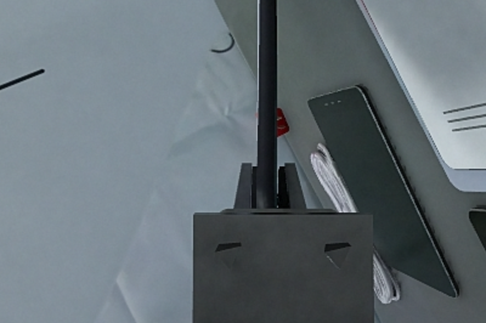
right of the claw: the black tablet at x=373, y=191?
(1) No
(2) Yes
2
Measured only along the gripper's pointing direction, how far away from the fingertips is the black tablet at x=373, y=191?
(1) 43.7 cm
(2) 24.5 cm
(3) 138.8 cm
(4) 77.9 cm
2
